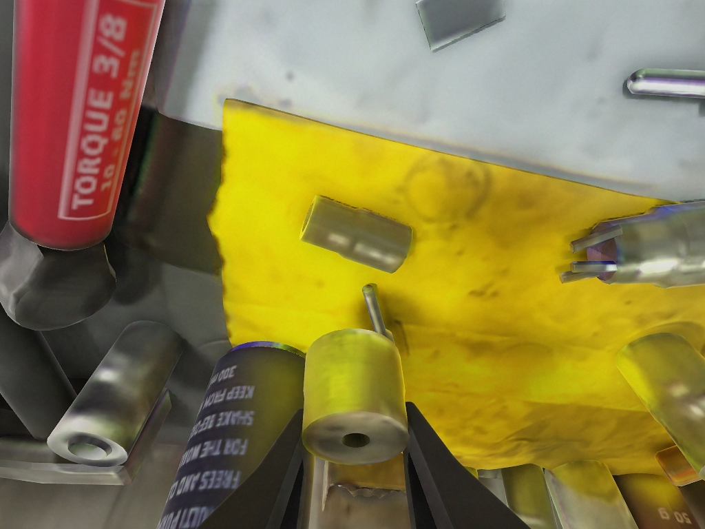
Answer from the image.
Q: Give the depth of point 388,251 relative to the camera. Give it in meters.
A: approximately 0.137 meters
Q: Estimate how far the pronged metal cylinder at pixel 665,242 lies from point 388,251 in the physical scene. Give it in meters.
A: approximately 0.090 meters
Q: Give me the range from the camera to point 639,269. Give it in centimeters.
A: approximately 13.0 centimeters
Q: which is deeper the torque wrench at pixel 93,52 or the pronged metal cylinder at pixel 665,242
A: the pronged metal cylinder
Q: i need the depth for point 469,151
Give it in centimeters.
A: approximately 13.0 centimeters
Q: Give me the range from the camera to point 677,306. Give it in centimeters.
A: approximately 17.2 centimeters
